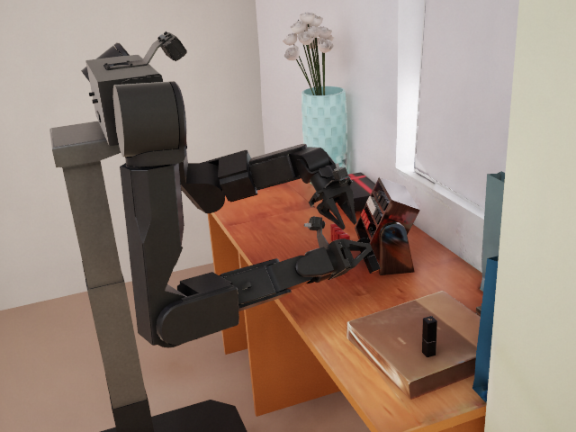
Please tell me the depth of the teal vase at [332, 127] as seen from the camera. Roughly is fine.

The teal vase at [332, 127] sits about 2.1 m away.

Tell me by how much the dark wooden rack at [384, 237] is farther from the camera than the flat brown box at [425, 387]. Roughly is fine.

By about 0.4 m.

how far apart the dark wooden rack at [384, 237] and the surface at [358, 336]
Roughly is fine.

About 0.3 m.

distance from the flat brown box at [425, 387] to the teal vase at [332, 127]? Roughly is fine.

Just about 1.1 m.

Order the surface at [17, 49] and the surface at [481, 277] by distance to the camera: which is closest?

That would be the surface at [481, 277].

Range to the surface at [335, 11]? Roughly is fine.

The surface at [335, 11] sits about 2.2 m away.

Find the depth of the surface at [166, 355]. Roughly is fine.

Its depth is about 2.6 m.

